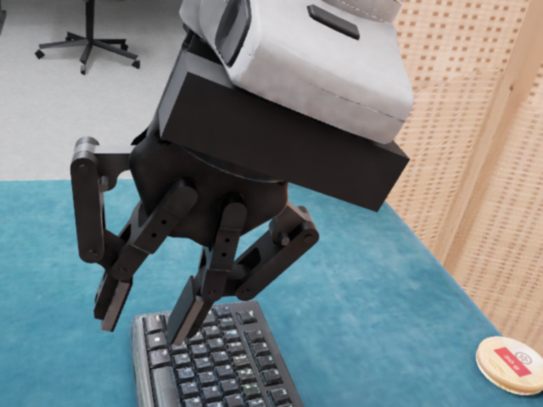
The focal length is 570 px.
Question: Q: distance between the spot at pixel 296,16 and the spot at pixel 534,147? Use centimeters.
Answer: 111.5 cm.

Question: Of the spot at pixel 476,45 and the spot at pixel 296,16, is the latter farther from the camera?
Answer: No.

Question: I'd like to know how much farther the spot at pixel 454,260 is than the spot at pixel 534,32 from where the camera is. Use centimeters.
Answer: 26.1 cm.

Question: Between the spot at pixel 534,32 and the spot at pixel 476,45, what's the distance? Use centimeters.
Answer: 12.4 cm.

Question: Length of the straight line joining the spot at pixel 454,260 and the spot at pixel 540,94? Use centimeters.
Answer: 41.7 cm.

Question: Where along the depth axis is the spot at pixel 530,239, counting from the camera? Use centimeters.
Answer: 127.0 cm.

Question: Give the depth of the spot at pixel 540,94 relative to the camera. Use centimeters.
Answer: 112.2 cm.

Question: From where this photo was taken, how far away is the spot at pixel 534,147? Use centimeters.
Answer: 117.3 cm.

